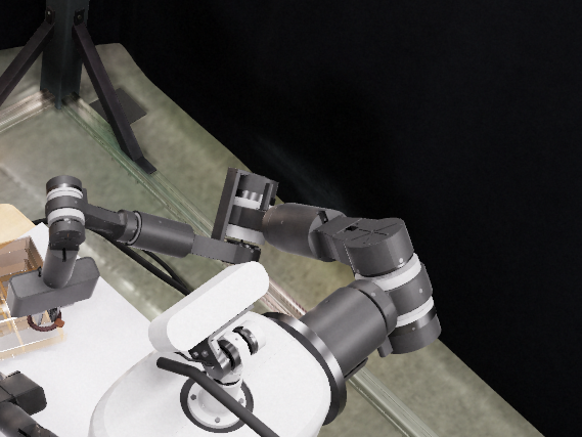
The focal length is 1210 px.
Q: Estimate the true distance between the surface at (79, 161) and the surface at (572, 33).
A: Roughly 1.54 m
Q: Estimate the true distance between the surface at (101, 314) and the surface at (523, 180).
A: Roughly 0.91 m
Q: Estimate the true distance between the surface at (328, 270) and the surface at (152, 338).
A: Roughly 1.93 m
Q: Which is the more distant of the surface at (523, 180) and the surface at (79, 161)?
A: The surface at (79, 161)
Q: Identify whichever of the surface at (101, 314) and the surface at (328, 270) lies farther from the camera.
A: The surface at (328, 270)
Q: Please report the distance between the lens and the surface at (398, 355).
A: Roughly 3.12 m
